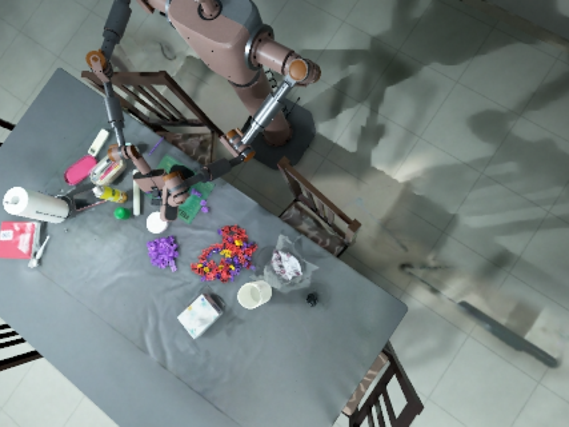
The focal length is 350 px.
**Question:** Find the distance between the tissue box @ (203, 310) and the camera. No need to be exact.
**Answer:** 1.5 m

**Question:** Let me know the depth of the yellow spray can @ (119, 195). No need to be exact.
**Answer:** 1.7 m

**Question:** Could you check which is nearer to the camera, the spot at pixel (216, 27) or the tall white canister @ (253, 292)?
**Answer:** the spot at pixel (216, 27)

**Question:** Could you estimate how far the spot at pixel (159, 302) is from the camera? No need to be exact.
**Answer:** 1.6 m

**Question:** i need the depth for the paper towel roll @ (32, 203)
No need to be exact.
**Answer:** 1.6 m

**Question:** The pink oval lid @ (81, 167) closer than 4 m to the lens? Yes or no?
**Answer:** yes

